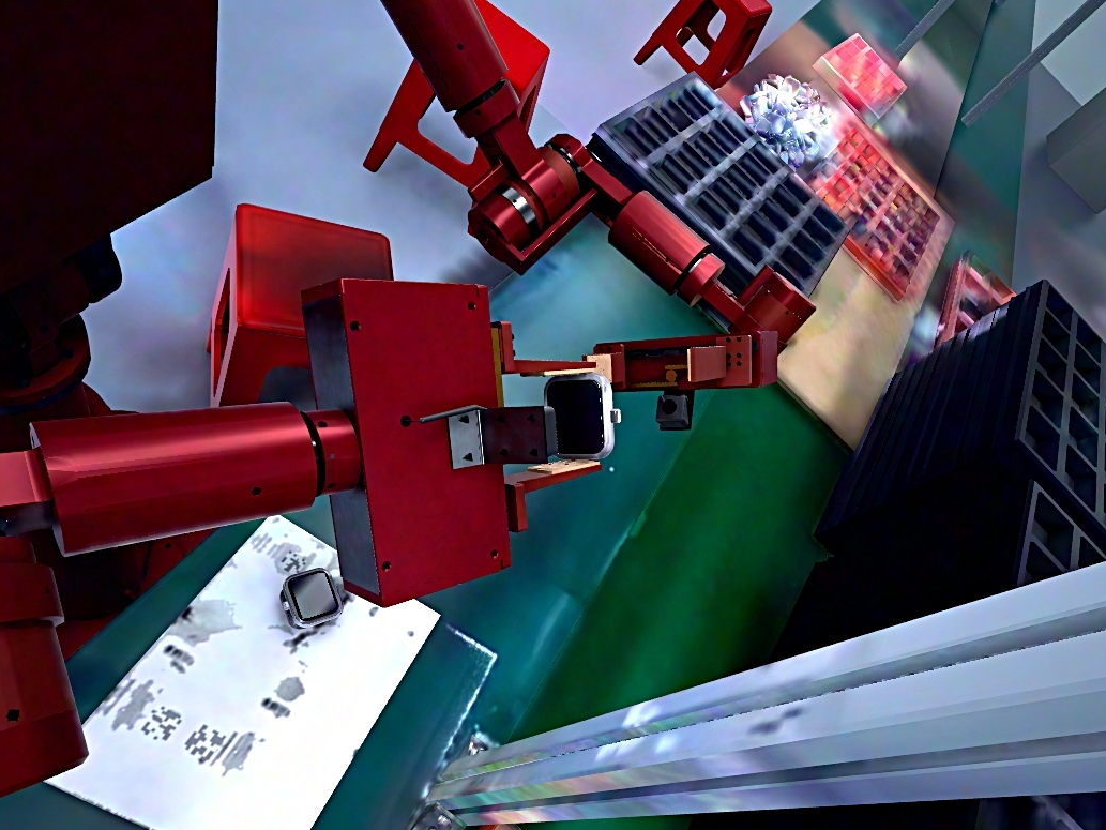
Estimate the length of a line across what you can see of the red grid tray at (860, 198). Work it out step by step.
Real size ≈ 34.2 cm
Opposite edges: (822, 160), (919, 262)
Size in the image = √((919 - 822)² + (262 - 160)²) = 141 px
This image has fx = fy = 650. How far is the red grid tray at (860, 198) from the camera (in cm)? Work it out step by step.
Distance from the camera = focal length · real size / size in the image = 650 · 34.2 / 141 = 157.7 cm
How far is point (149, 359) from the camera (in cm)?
142.8
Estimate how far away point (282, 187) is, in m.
1.790
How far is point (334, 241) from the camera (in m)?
1.212
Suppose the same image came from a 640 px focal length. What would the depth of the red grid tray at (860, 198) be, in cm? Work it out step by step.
Distance from the camera = focal length · real size / size in the image = 640 · 34.2 / 141 = 155.2 cm
